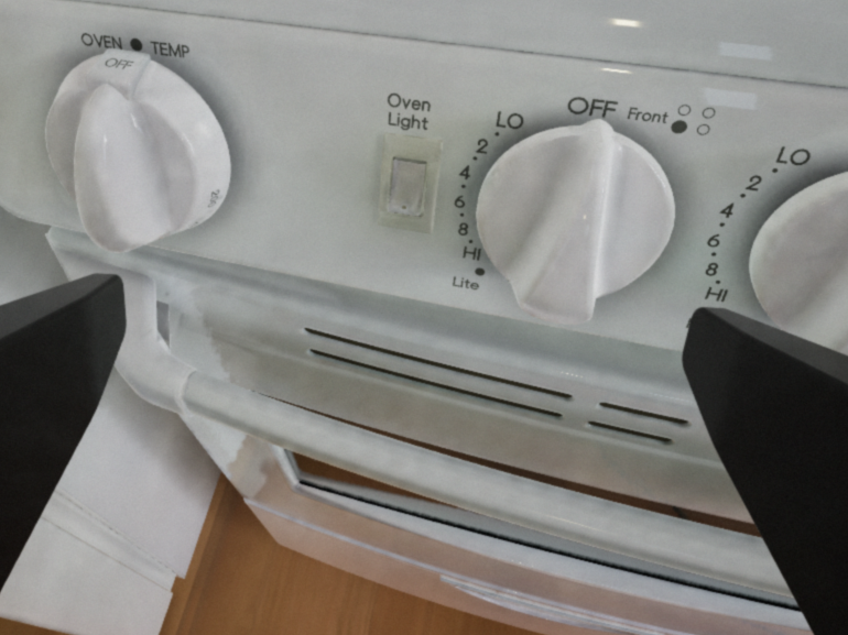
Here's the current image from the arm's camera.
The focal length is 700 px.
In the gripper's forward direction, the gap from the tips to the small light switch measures 0.100 m.
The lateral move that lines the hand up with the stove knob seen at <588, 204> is 0.046 m to the right.
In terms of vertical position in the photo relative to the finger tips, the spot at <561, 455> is further down.
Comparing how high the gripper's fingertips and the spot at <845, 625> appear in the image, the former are higher.
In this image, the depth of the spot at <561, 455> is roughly 0.317 m.
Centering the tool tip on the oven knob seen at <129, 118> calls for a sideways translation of 0.073 m to the left.
